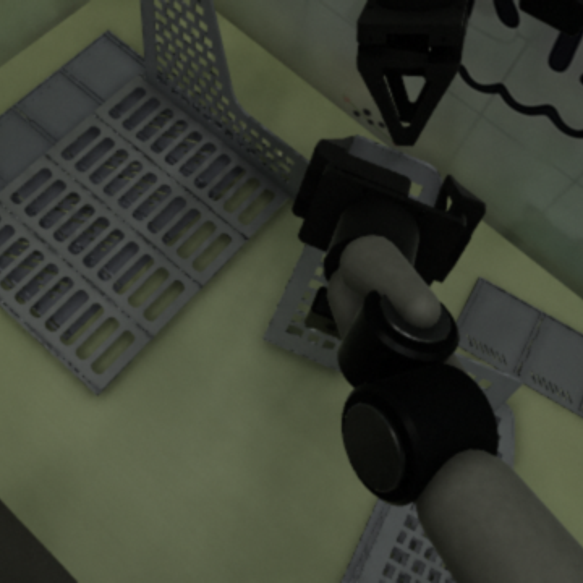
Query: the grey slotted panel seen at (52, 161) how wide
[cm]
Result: 31.8 centimetres or so.
